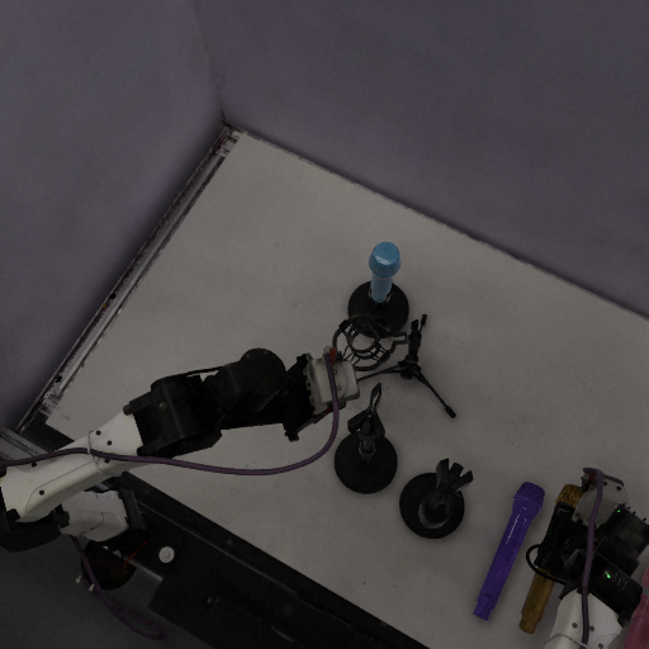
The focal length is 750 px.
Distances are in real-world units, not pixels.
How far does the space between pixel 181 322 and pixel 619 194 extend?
0.798 metres

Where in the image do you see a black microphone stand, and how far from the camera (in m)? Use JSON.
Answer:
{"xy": [410, 369], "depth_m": 1.316}

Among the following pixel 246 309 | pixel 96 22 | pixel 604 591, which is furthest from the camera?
pixel 246 309

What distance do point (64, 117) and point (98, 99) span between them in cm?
7.8

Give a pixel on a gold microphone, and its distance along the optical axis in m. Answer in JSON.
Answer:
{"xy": [539, 590], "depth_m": 1.139}

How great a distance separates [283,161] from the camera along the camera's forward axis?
1545 millimetres

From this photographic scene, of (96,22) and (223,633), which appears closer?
(96,22)

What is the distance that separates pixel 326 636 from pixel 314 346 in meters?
0.501

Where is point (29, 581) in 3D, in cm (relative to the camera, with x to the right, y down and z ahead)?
(-49.7, 43.3, 126.5)

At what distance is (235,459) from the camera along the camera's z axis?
1.330m

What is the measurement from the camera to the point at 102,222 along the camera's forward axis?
1.347 meters

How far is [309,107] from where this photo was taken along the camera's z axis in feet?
4.497

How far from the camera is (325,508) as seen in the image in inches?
50.97

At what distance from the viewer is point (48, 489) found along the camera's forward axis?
2.762 ft

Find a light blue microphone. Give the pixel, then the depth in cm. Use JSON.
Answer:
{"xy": [383, 278], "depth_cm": 108.1}

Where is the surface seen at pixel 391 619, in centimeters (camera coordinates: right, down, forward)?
(10.9, 48.3, 122.9)

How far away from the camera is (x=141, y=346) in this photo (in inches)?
55.54

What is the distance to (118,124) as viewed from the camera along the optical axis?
4.110 ft

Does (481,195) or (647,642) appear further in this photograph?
(481,195)

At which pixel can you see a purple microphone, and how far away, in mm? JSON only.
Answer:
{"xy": [508, 549], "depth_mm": 1226}

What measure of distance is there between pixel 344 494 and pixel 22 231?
2.233 ft
